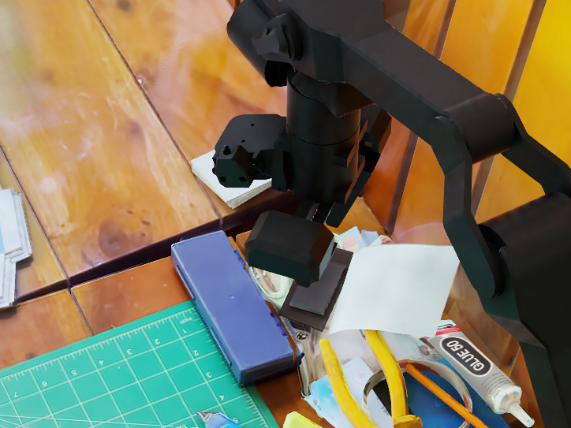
the dark blue pencil case located at (238,299) camera distance (meters)	1.40
camera depth of the blue utility knife located at (218,424) (meters)	1.33
sensor-to-glue tube located at (465,362) distance (meters)	1.36
the glue tube located at (465,362)–the blue utility knife located at (218,424) distance (meters)	0.21
distance the dark blue pencil case located at (238,299) to the spot at pixel (415,288) (meters)	0.15
the spot at pixel (260,12) observed depth (meters)	1.28
which farther the spot at pixel (257,242) vs the spot at pixel (546,218)	spot at pixel (257,242)
range to the spot at pixel (130,395) (meters)	1.36
